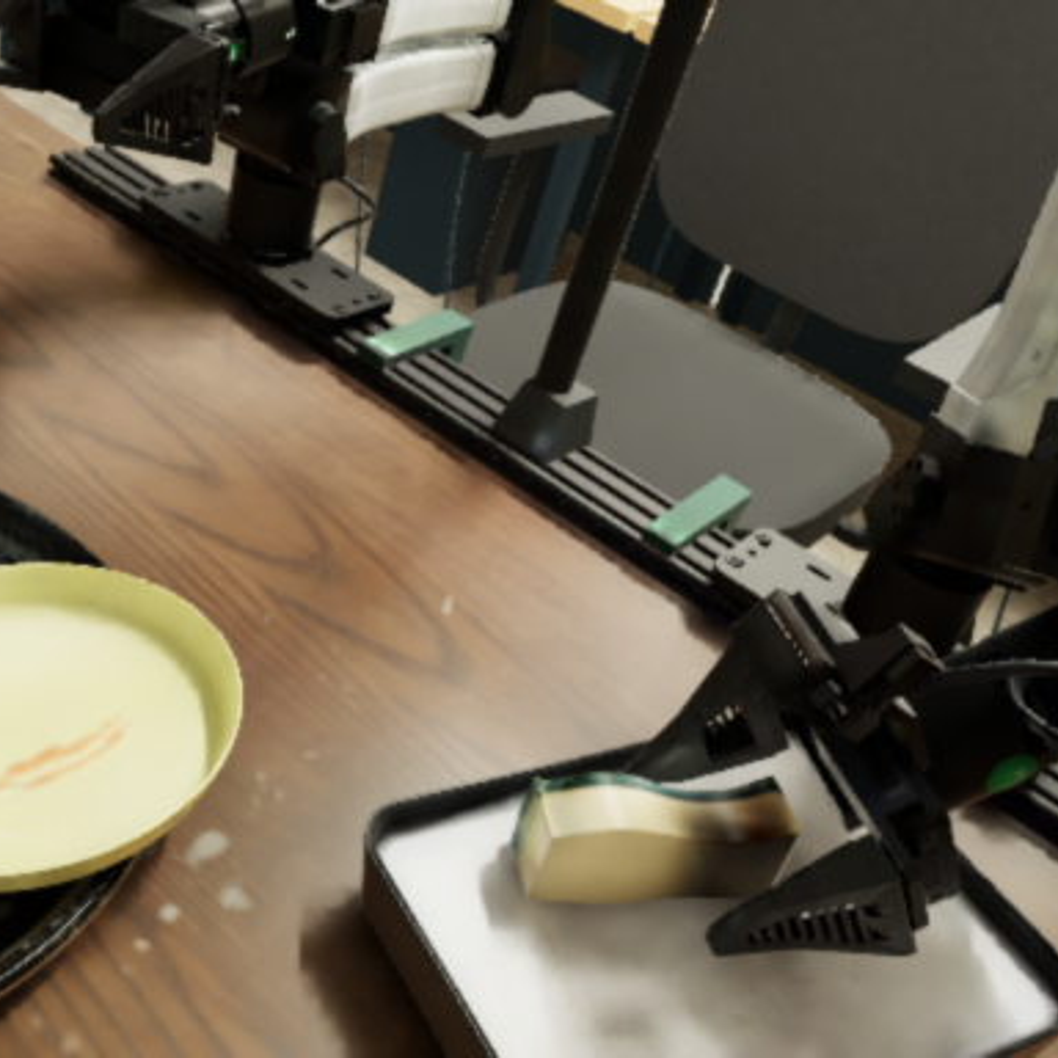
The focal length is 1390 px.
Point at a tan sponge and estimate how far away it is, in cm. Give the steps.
Location: (720, 852)
Edges: (510, 837), (798, 837)
Size in pixels = 798 − 510 = 288 px
True size ≈ 11.8 cm
Depth = focal length × true size / size in pixels = 1390 × 11.8 / 288 = 57.0 cm
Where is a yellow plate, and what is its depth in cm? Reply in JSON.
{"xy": [84, 748], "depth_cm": 57.9}
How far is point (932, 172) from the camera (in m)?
1.572
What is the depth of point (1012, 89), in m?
1.507
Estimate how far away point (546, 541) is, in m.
0.825
